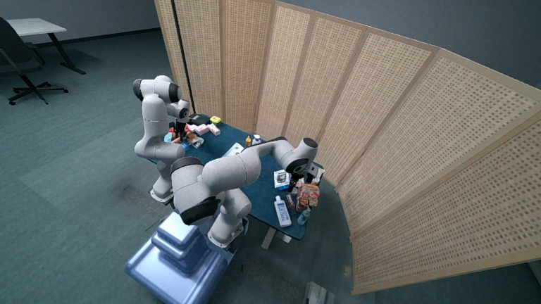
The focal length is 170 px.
**Question:** How far away from the viewer does the white bottle at (x=283, y=217) sit?
**Answer:** 1.15 m

**Question:** is the spot at pixel (x=428, y=274) more distant from the lens than the spot at pixel (x=210, y=58)
(Y/N)
**Answer:** N

**Question:** What's the range from the camera to the spot at pixel (x=290, y=135)?
**Answer:** 2.44 m

**Question:** What distance is the black zip case at (x=197, y=119) from the camera at?
**Answer:** 1.71 m

**Question:** Say the depth of the spot at pixel (x=341, y=21).
**Answer:** 1.43 m

**Question:** Tell me: the spot at pixel (x=222, y=162) or the spot at pixel (x=341, y=163), which is nearer the camera?
**Answer:** The spot at pixel (x=222, y=162)

